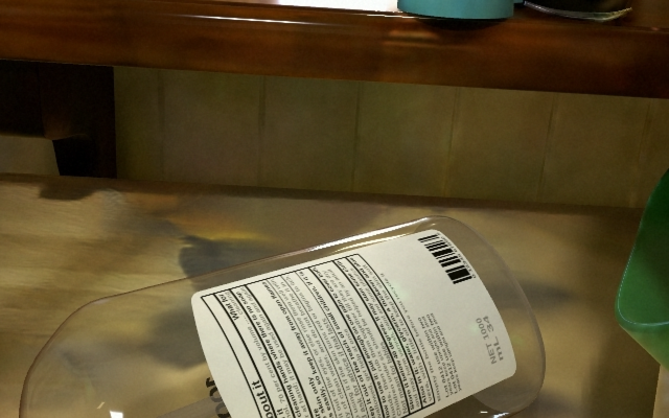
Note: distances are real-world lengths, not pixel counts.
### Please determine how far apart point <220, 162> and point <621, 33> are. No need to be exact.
14 inches

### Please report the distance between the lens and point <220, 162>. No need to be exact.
26 inches

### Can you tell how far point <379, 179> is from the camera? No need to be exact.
26 inches

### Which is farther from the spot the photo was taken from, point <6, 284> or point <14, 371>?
point <6, 284>

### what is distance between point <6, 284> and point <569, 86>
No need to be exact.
14 inches

